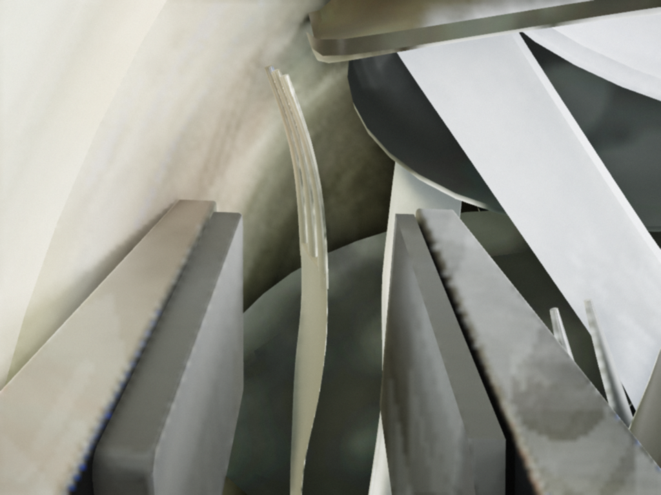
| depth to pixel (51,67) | 50 millimetres |
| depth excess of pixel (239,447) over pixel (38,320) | 62 millimetres |
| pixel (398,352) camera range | 64 millimetres |
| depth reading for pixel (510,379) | 40 millimetres |
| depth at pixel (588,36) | 96 millimetres |
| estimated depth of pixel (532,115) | 85 millimetres |
